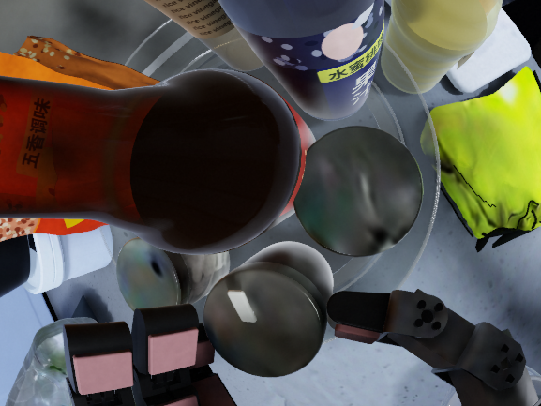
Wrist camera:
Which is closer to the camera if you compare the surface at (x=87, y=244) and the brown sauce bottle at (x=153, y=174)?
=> brown sauce bottle at (x=153, y=174)
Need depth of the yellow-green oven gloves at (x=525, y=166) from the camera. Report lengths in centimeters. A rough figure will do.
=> 16
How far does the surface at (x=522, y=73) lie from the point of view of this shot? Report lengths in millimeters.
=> 149
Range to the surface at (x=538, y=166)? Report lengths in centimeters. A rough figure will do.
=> 15
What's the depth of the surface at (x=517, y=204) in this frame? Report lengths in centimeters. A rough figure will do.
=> 17
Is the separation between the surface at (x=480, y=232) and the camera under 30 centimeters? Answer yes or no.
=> Yes
